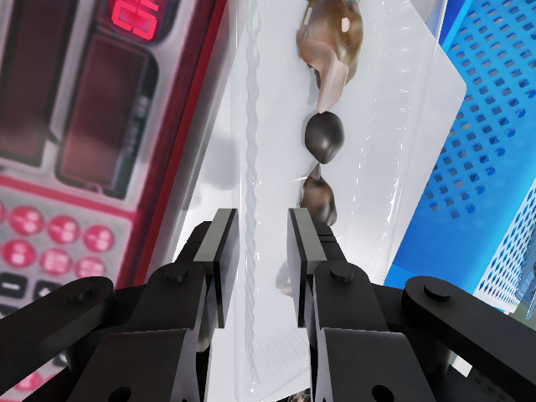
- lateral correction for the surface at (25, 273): Left.
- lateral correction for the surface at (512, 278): Right.
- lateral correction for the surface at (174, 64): Left.
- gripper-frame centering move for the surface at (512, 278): 322 mm right; 180 mm down.
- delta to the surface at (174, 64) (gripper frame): 43 mm left; 61 mm up; 62 mm forward.
